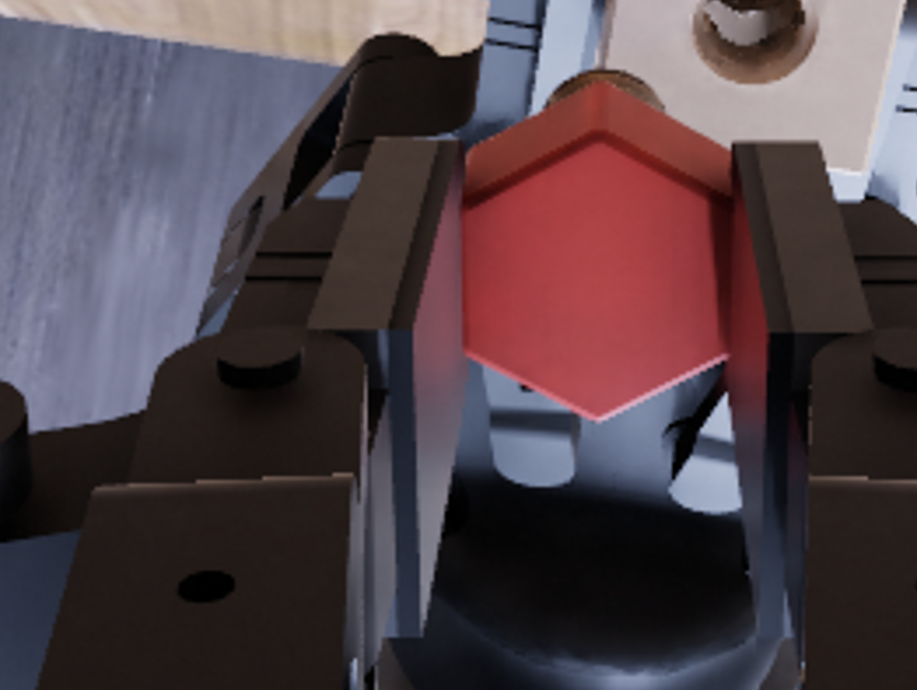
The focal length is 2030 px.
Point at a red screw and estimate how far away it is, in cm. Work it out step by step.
Position in the image: (554, 197)
Opposite edges: (462, 245), (730, 245)
Apparent span = 730 − 462 = 268 px
True span ≈ 2.1 cm
Distance from the camera = focal length × true span / apparent span = 2030 × 2.1 / 268 = 15.9 cm
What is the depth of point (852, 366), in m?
0.12
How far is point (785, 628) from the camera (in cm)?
13.2
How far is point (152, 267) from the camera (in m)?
2.07
